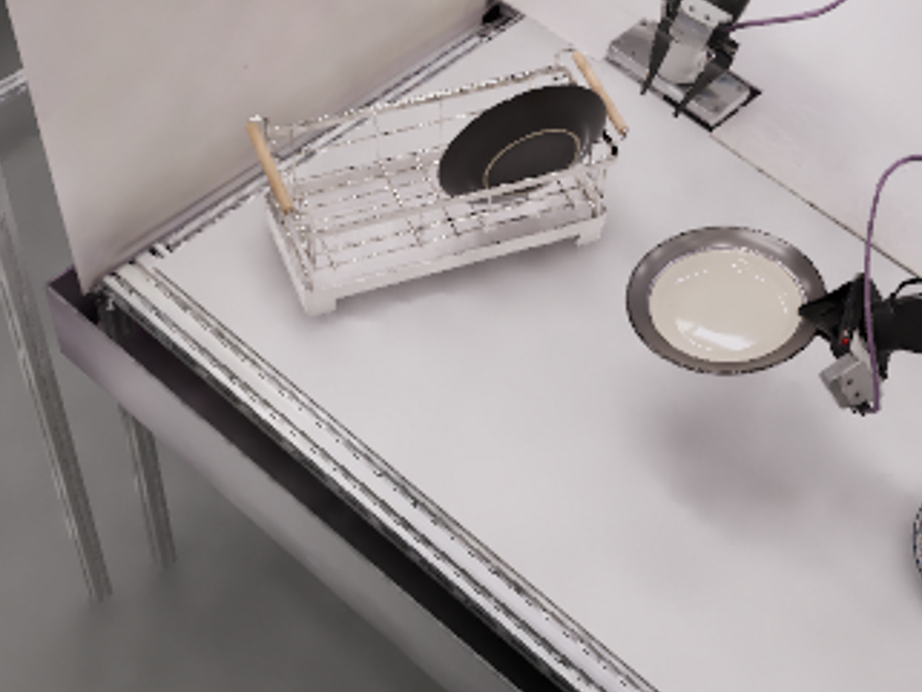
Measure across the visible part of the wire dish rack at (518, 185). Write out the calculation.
Actual size ≈ 45.0 cm
Opposite edges: (273, 207), (620, 116)
Apparent size = √((620 − 273)² + (207 − 116)²) = 359 px
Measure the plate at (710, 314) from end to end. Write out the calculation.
Actual size ≈ 20.1 cm
Opposite edges: (626, 301), (804, 301)
Apparent size = 804 − 626 = 178 px
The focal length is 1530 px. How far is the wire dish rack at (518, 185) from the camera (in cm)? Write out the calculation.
Depth = focal length × actual size ÷ apparent size = 1530 × 45.0 ÷ 359 = 191.8 cm
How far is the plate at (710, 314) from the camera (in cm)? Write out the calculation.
Depth = focal length × actual size ÷ apparent size = 1530 × 20.1 ÷ 178 = 172.8 cm
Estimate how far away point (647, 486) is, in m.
1.807
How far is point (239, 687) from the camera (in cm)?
240.3
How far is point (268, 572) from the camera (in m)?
2.529
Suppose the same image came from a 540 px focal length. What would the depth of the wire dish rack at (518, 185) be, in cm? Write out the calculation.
Depth = focal length × actual size ÷ apparent size = 540 × 45.0 ÷ 359 = 67.7 cm
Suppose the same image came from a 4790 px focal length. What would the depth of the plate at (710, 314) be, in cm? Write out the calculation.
Depth = focal length × actual size ÷ apparent size = 4790 × 20.1 ÷ 178 = 540.9 cm
